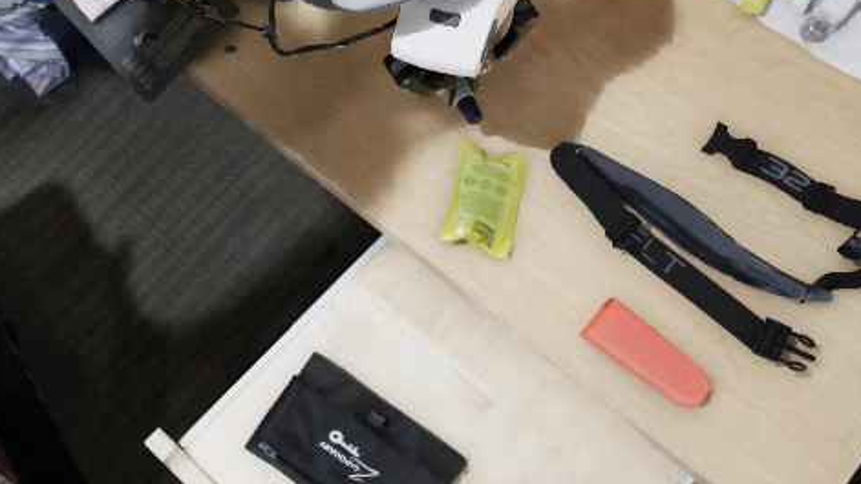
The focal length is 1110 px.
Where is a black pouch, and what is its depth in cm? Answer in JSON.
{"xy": [322, 430], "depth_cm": 96.2}
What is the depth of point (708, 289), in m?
0.907
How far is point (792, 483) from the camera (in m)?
0.870
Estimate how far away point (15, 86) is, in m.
1.923
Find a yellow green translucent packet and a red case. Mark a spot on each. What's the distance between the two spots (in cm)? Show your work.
Yellow green translucent packet: at (496, 189), depth: about 96.5 cm
Red case: at (609, 326), depth: about 91.1 cm
Difference in the image plane: about 14.0 cm
Depth difference = 96.5 - 91.1 = 5.4 cm
Straight-line distance = sqrt(difference in the image plane^2 + depth difference^2) = sqrt(14.0^2 + 5.4^2) = 15.0 cm
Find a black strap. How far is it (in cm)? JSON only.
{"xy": [607, 179], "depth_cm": 94.8}
